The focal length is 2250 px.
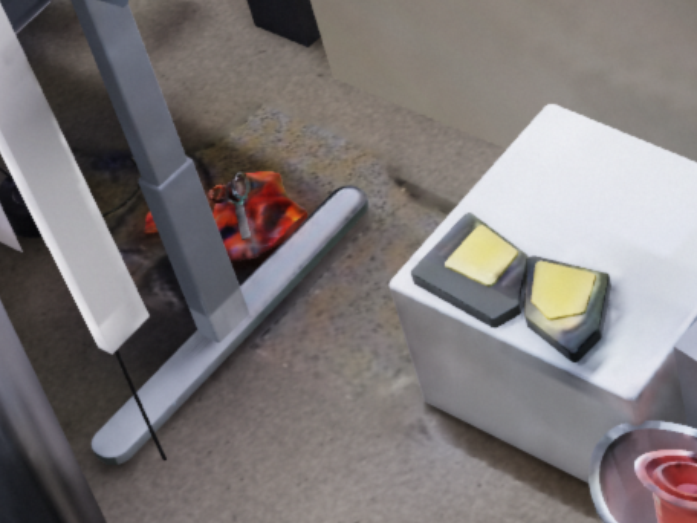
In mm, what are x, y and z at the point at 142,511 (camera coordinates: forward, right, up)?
(3533, -321, -390)

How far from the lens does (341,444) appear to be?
3.537 m

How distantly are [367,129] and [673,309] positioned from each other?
98.5 cm

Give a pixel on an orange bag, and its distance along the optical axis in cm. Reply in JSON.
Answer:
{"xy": [282, 217], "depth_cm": 386.5}

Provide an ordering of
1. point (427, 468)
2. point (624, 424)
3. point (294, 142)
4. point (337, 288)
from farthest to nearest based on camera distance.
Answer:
1. point (294, 142)
2. point (337, 288)
3. point (427, 468)
4. point (624, 424)

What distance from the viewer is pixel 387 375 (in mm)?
3617

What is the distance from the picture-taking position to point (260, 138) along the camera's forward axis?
4.088 m

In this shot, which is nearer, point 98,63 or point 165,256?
point 98,63

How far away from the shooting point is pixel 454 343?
3352 mm

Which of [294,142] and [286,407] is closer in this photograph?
[286,407]

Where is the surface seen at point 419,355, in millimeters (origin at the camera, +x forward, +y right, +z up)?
(3458, 109, -144)

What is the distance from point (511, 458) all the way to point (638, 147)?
0.516m

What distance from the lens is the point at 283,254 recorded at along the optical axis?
3.812 meters

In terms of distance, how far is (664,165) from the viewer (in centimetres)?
341.7

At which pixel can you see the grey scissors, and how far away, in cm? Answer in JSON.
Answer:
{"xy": [242, 224], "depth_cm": 386.3}

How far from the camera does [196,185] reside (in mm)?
3514

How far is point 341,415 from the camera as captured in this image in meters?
3.580

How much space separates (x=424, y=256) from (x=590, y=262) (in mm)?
258

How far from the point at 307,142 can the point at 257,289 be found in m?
0.393
